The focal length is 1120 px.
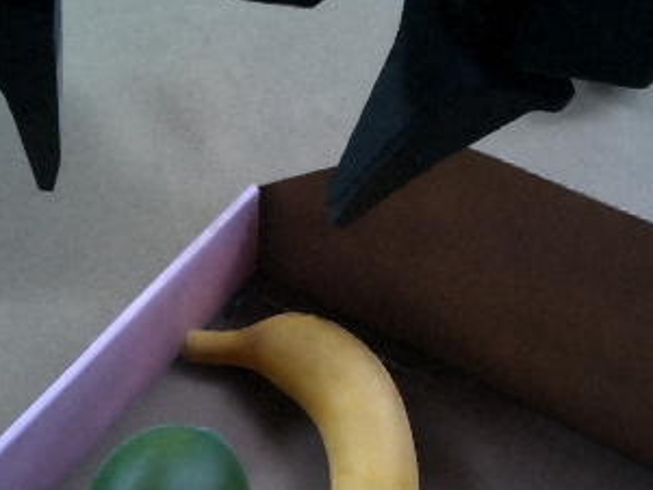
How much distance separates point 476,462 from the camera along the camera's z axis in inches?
17.73

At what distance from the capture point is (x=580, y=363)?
0.444 metres

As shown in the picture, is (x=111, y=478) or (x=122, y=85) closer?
(x=111, y=478)

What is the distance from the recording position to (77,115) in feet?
1.921

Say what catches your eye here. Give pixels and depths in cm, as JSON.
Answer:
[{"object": "yellow banana", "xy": [385, 480], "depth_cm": 39.9}]

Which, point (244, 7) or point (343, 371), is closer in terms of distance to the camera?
point (343, 371)

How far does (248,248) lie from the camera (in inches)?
19.45

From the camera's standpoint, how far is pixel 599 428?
0.457 meters

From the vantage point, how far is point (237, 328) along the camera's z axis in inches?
19.25

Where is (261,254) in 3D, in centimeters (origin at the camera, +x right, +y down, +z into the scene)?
(-2.9, 0.4, 50.6)

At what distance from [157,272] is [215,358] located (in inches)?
2.65

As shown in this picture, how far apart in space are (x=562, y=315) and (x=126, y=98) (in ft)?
0.910

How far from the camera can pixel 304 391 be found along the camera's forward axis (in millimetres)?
438

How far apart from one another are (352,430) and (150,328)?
0.297 feet

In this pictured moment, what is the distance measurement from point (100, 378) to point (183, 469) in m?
0.068

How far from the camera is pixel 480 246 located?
1.433ft

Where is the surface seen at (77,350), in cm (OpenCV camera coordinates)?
(-10.7, 4.5, 47.7)

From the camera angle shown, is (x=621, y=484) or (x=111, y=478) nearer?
(x=111, y=478)
